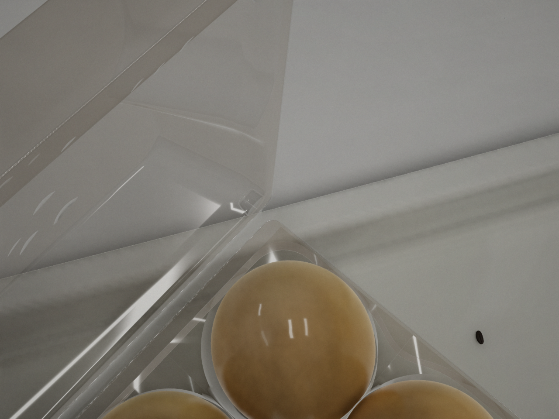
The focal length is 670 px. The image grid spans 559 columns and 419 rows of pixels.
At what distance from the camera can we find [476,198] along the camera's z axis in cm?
22.0

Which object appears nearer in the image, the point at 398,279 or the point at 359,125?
the point at 398,279

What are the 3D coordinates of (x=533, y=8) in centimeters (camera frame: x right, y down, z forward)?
(10.8, -8.5, 28.2)

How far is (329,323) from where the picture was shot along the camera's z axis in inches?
6.30

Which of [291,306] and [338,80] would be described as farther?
[338,80]

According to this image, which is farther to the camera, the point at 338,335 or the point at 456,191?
the point at 456,191

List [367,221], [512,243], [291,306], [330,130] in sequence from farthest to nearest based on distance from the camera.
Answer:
[330,130], [512,243], [367,221], [291,306]

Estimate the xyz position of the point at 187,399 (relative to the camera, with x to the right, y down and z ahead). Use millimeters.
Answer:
(-23, 47, 167)

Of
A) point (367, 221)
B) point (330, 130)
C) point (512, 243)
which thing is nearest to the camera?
point (367, 221)

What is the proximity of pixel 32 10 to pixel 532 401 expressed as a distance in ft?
0.82

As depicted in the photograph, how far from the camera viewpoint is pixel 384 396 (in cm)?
16.5

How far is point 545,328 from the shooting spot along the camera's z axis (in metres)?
0.22

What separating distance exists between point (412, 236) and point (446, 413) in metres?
0.09

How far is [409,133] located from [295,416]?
13.2cm

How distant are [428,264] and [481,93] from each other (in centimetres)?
7.9

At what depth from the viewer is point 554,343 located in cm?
22.1

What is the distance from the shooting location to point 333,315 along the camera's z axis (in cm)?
16.2

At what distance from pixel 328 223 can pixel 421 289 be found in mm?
44

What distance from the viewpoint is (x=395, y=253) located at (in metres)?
0.23

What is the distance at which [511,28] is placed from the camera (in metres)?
0.28

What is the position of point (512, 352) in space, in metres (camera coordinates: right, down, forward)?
(0.077, 0.047, 0.220)

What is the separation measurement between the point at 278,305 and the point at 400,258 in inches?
3.42

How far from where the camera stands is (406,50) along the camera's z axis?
27.5 cm
